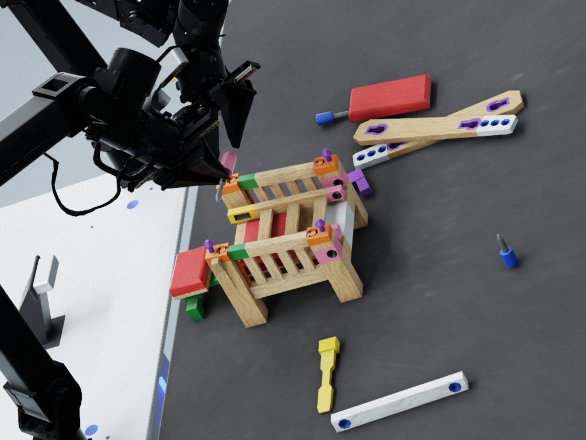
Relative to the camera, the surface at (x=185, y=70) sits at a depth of 2.9 metres.
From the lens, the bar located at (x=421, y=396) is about 2.7 metres away.
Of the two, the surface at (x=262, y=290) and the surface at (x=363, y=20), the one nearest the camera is the surface at (x=262, y=290).
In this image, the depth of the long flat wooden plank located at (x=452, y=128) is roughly 3.0 metres.
